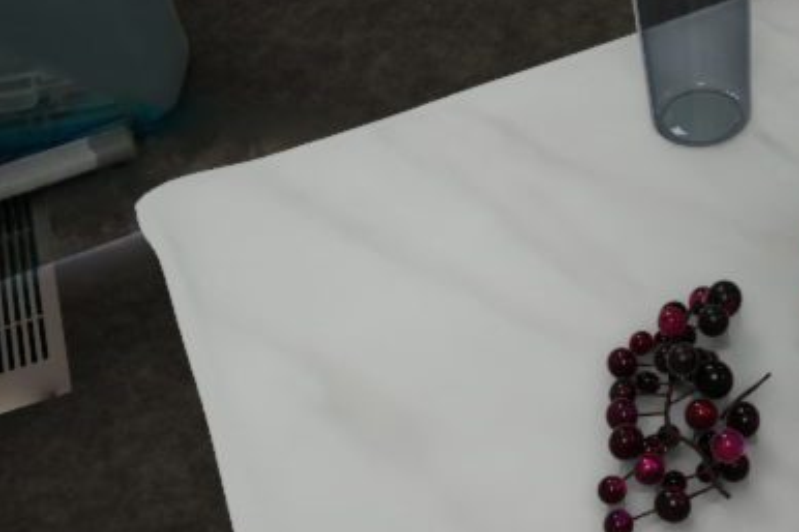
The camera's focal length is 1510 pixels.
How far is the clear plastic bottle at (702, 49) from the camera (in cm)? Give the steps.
Physical size ≈ 6.9 cm
Edge pixels: (639, 51), (751, 49)
Size in the image = √((751 − 639)² + (51 − 49)²) = 112 px
Depth = focal length × physical size / size in the image = 1510 × 6.9 / 112 = 93.0 cm
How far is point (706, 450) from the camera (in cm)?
81.4
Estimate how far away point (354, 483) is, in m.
0.84
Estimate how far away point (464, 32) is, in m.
2.29
